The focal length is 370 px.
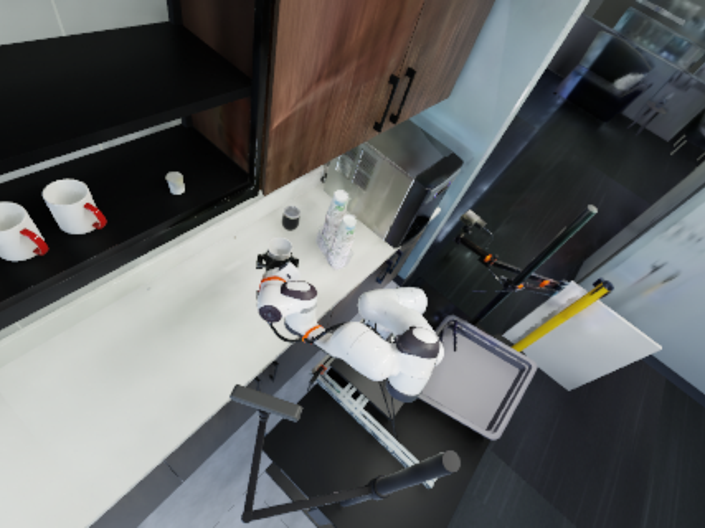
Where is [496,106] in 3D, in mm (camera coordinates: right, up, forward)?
(691, 754, 1761)

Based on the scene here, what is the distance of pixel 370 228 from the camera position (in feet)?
6.652

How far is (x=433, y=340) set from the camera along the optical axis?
972 mm

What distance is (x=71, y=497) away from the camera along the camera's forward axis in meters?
1.125

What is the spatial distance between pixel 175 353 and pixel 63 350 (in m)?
0.357

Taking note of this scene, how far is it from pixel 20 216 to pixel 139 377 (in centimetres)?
72.7

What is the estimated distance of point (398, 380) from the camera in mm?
1000

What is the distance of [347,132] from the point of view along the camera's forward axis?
4.297ft

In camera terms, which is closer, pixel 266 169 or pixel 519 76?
pixel 266 169

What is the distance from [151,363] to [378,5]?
137.3 centimetres

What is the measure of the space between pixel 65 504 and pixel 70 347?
495 mm

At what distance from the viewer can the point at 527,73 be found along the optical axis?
63.11 inches

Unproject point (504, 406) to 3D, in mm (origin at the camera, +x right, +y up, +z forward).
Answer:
(625, -586, 1505)

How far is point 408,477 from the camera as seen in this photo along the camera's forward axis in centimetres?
75.1

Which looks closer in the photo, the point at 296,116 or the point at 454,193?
the point at 296,116

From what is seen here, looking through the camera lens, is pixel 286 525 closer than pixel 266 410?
No

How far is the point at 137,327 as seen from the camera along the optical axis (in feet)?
4.756
